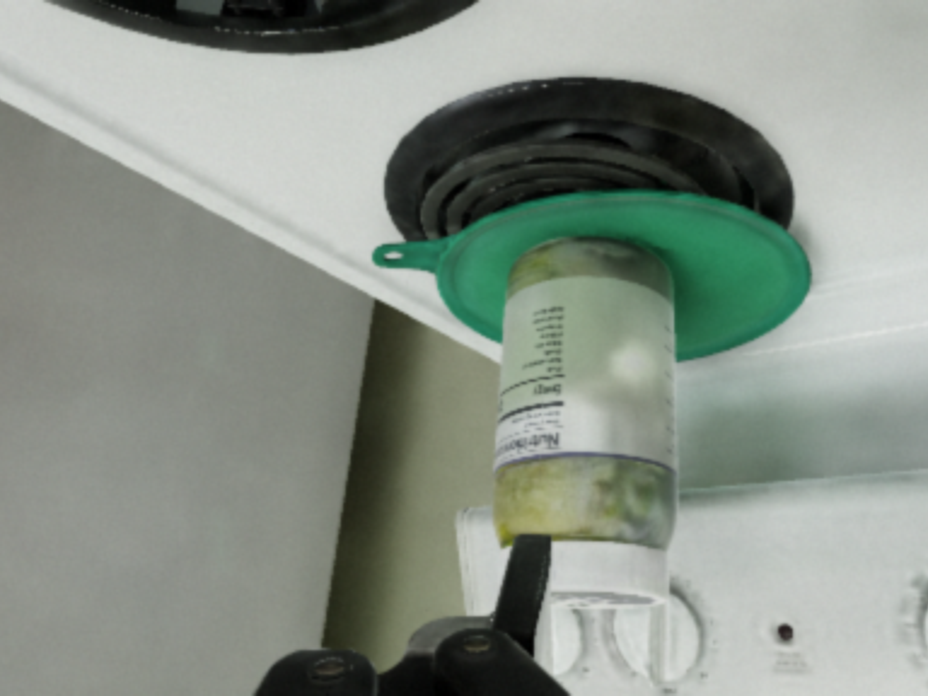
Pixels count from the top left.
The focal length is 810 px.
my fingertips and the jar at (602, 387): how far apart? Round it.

18 cm away.

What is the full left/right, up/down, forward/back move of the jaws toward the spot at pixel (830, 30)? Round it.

Approximately 5 cm to the right, 13 cm up and 15 cm forward.

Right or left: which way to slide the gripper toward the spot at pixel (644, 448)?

It's left for the spot at pixel (644, 448).

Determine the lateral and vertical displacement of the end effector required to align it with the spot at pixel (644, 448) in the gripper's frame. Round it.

The alignment correction needed for the spot at pixel (644, 448) in the gripper frame is 1 cm to the left and 3 cm down.

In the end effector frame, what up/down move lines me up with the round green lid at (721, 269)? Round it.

Approximately 3 cm up.

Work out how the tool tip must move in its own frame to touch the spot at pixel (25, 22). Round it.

In the end effector's own frame, reaching the spot at pixel (25, 22) takes a move of 24 cm to the left, 13 cm up and 15 cm forward.

